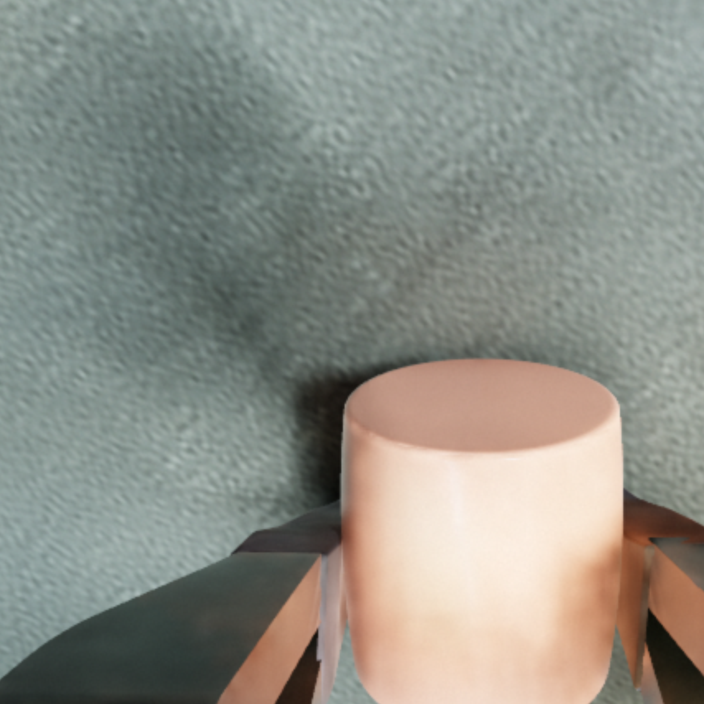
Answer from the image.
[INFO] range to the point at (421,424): 0.12 meters
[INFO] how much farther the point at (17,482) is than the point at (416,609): 0.04 meters
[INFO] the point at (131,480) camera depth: 0.16 meters
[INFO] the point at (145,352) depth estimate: 0.15 meters
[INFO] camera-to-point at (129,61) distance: 0.14 meters
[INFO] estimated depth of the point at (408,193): 0.14 meters
